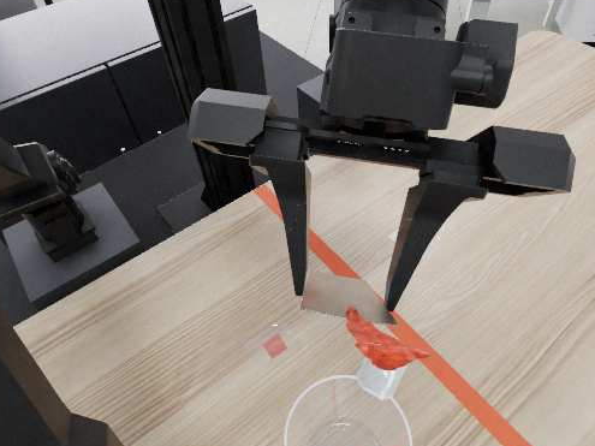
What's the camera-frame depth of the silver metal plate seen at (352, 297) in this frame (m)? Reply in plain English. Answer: About 0.245 metres from the camera.
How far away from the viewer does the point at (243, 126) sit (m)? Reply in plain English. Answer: Approximately 0.211 metres.
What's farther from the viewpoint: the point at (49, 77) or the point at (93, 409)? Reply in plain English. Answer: The point at (49, 77), by depth.
